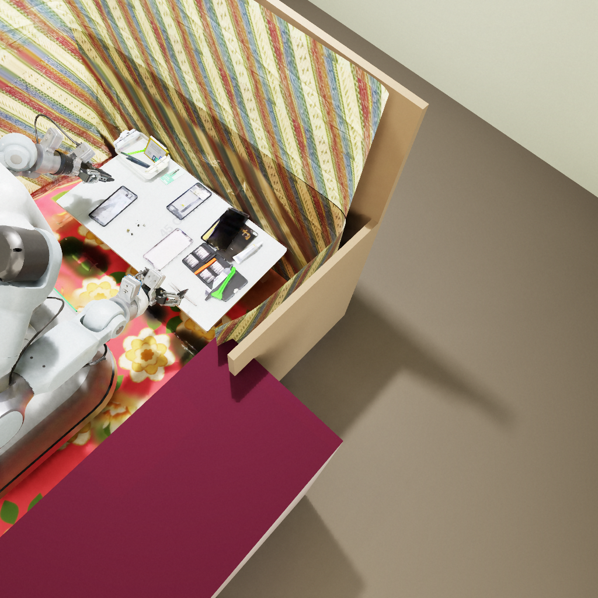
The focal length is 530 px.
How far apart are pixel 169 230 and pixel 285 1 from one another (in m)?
1.619

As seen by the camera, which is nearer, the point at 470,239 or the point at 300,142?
the point at 300,142

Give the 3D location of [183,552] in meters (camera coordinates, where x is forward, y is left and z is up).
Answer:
(1.102, 0.242, -0.529)

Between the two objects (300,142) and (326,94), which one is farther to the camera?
(300,142)

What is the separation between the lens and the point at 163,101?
1.600 metres

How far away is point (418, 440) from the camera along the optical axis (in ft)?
5.746

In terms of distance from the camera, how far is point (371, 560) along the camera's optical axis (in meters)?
1.583

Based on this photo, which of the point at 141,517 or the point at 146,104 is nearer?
the point at 141,517

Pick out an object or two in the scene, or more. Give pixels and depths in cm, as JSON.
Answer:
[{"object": "grey phone chassis", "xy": [190, 202], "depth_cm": 176.9}, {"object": "clear plastic tool box", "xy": [134, 138], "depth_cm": 182.9}, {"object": "black screen", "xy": [221, 241], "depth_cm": 170.4}, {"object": "black screwdriver bit case", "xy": [205, 251], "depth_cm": 168.7}, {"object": "pink phone back cover", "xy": [162, 257], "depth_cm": 166.9}]

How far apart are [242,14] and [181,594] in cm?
123.0

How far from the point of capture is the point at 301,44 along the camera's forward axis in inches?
43.38

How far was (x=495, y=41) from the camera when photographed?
2.128m

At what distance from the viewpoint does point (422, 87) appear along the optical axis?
2.471 metres

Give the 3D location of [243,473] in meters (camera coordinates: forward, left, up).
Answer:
(1.179, 0.123, -0.391)

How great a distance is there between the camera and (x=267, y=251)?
5.625ft

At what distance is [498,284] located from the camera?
2.039m

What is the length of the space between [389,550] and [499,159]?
166.5 centimetres

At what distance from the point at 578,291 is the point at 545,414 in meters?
0.540
